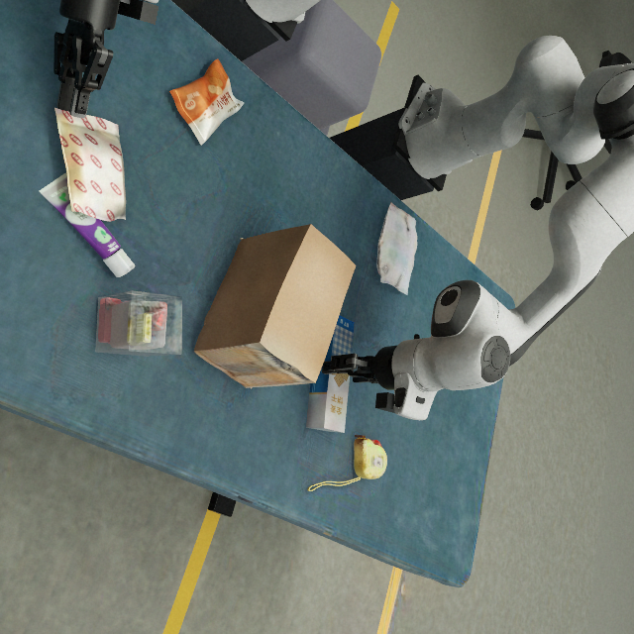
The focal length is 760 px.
- depth reading for the orange snack bag at (209, 102): 1.26 meters
- the yellow tape measure at (371, 457) depth (from camera): 1.43 meters
- nearer to lens (the spot at (298, 246) / the spot at (3, 595)): the spot at (298, 246)
- the cardboard box at (284, 303) depth estimate: 1.15 meters
